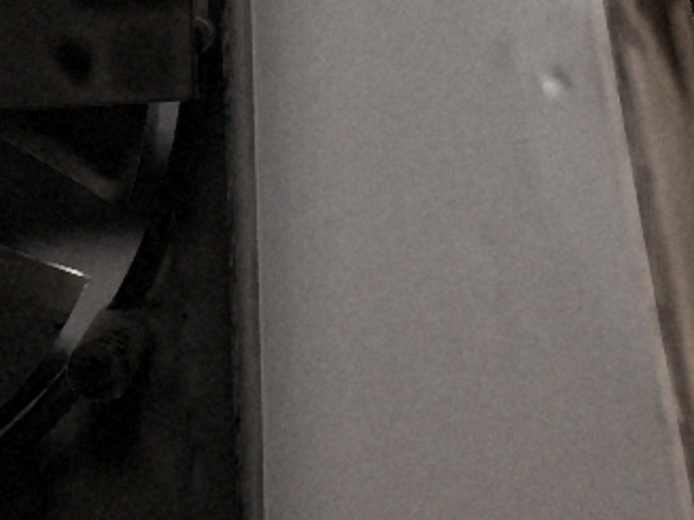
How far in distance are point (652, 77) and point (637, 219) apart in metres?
0.011

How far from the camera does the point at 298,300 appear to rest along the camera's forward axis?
0.343 ft

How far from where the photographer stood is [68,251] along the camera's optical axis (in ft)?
0.339

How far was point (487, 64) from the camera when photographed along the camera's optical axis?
101mm

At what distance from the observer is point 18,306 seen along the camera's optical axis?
9.4 centimetres

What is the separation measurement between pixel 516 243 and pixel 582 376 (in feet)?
0.039

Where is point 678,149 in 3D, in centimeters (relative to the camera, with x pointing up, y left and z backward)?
(0.8, -2.5, -10.2)

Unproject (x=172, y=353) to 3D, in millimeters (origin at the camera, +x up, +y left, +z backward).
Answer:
(-7, 13, -103)

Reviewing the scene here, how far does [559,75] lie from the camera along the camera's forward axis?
10.1cm

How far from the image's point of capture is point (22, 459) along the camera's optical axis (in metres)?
0.105

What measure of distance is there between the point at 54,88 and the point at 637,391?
51mm

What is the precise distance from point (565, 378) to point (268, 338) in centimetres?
2.3

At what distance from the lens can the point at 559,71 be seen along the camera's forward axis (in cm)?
10.1

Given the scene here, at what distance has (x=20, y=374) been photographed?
0.318ft

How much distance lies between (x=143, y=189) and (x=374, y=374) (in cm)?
2.3

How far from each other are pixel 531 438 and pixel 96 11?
0.159 feet

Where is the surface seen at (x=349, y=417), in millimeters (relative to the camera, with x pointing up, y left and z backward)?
(-12, 0, -107)

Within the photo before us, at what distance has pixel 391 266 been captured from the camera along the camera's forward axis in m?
0.104
